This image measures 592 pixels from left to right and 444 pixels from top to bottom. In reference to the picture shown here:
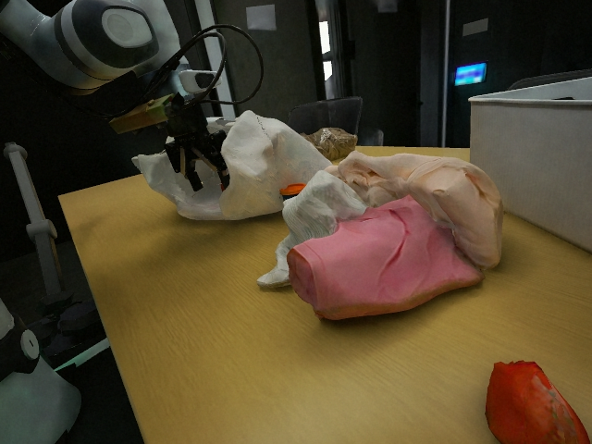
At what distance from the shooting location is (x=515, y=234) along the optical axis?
0.39m

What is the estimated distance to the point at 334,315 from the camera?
28.2 cm

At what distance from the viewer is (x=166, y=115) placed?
435 mm

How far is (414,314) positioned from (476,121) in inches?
13.94

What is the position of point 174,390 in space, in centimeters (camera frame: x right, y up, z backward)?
(-10.2, -14.1, -25.4)

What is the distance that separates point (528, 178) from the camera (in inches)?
15.52

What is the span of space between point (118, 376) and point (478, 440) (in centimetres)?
44.6

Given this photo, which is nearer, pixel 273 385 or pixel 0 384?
pixel 273 385

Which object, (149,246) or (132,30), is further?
(149,246)

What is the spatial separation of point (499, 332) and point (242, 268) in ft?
0.98

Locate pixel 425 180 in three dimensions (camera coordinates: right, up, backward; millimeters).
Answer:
(148, 47, -347)

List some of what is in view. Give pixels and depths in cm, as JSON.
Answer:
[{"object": "pink cloth", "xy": [391, 278], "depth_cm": 27.8}]

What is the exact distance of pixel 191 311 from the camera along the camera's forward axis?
0.35m

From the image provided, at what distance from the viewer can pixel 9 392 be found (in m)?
0.32

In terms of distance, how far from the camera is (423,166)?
1.182ft

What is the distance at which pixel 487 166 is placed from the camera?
1.555 ft

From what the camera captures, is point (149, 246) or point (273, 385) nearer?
point (273, 385)

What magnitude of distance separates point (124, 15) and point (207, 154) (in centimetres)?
22.3
